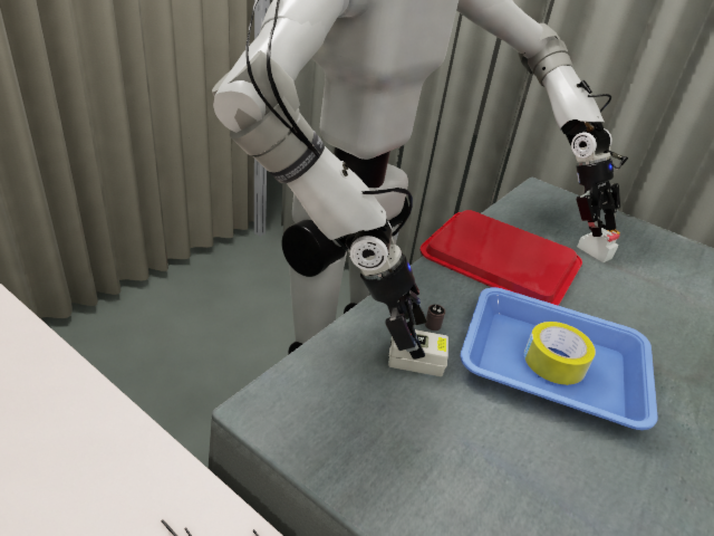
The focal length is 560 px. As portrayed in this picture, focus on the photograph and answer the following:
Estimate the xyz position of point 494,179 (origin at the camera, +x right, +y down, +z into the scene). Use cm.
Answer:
(45.2, -29.1, 183.4)

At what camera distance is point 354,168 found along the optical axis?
1.204 meters

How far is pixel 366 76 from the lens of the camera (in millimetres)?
1016

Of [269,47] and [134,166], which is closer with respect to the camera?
[269,47]

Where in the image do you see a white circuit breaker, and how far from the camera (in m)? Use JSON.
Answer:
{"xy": [602, 250], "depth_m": 1.305}

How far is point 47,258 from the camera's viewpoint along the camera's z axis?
1.818 metres

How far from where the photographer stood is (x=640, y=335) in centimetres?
104.7

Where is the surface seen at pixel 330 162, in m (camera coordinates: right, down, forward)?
(-0.035, -0.142, 0.750)

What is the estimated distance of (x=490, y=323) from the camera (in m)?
1.077

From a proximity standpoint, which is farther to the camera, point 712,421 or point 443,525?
point 712,421

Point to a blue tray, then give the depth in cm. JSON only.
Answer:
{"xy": [488, 355], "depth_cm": 100.6}

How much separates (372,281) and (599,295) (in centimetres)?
61.5

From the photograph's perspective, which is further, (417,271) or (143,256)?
(143,256)

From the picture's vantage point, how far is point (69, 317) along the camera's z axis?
6.664 feet

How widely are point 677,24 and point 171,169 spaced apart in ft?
5.416

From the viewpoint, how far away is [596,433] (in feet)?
2.927

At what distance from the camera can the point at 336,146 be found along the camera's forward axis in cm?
118.3

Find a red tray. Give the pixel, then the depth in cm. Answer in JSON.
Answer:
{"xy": [509, 246], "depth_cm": 127.7}

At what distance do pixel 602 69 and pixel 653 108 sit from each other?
0.530 ft

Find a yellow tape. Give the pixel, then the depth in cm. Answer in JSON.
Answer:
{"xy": [555, 333], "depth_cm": 101.9}

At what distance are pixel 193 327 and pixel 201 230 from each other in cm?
48.6
